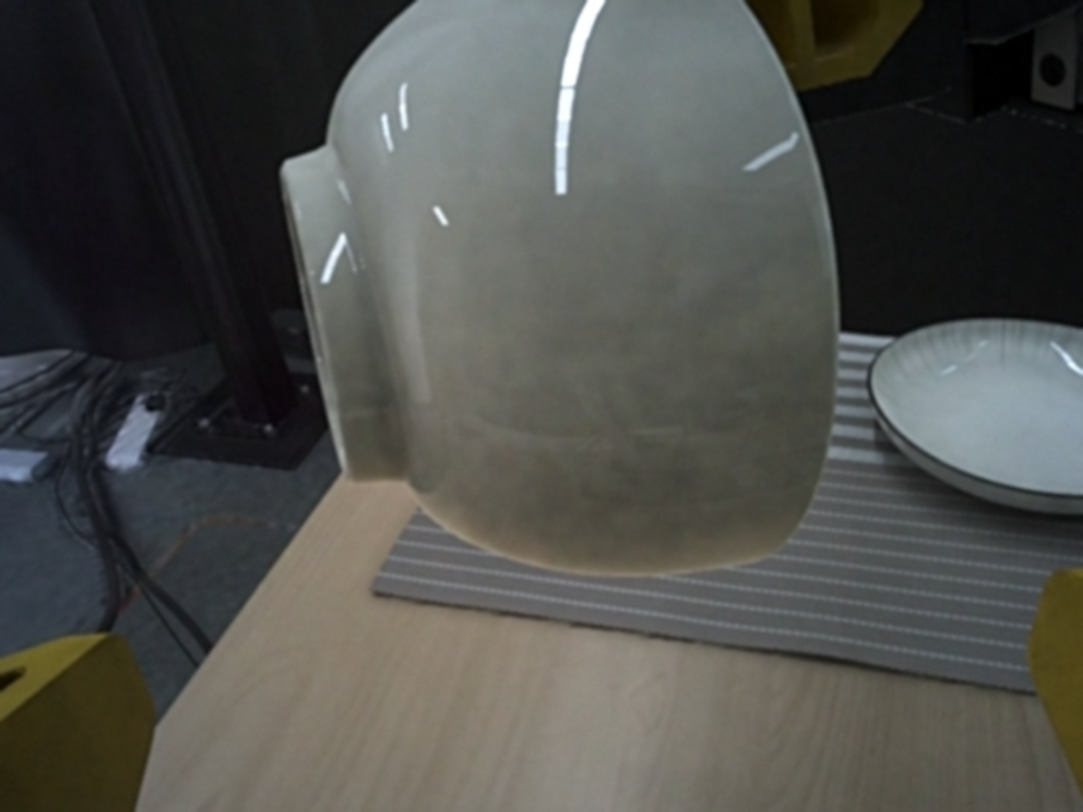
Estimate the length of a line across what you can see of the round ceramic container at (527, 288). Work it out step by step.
Actual size ≈ 7.5 cm
Endpoints: (301, 288), (837, 288)
Size in the image = 837 − 301 = 536 px
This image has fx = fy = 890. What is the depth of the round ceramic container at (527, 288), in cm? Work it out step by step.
Depth = focal length × actual size ÷ size in the image = 890 × 7.5 ÷ 536 = 12.5 cm
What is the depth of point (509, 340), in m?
0.118
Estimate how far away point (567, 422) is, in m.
0.122
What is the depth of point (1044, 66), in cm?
15.7
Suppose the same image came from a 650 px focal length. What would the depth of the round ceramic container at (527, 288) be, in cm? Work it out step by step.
Depth = focal length × actual size ÷ size in the image = 650 × 7.5 ÷ 536 = 9.1 cm
